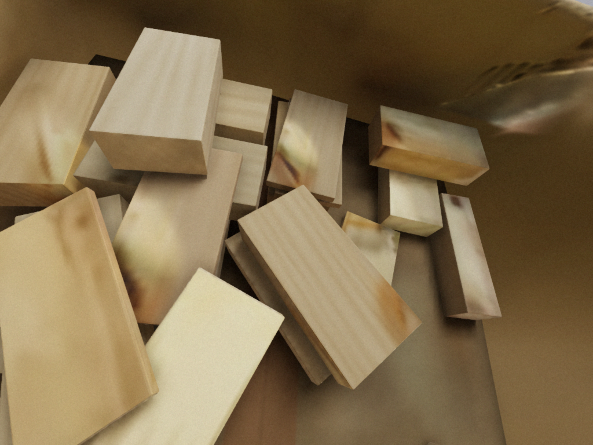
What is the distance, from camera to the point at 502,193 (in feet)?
0.65

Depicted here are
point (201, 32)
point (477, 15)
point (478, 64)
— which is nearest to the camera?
point (477, 15)

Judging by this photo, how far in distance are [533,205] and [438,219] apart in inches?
2.45

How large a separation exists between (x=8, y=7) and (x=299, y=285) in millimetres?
224

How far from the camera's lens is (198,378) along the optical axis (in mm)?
100

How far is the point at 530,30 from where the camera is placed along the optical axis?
6.28 inches

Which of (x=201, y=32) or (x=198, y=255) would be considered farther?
(x=201, y=32)

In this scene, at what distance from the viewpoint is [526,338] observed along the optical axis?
0.16m

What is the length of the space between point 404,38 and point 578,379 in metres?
0.24

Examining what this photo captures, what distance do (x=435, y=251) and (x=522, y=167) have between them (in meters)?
0.09

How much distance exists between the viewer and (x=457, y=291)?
176 millimetres

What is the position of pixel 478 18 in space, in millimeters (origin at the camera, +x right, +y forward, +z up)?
(119, 161, 133)

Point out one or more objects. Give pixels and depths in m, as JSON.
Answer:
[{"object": "wooden block", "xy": [367, 320], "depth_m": 0.119}]

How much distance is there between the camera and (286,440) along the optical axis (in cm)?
13.7

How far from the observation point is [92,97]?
15.8 centimetres

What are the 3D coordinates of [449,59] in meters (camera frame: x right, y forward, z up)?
(0.116, 0.187, 0.124)

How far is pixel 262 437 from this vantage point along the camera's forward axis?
0.14m
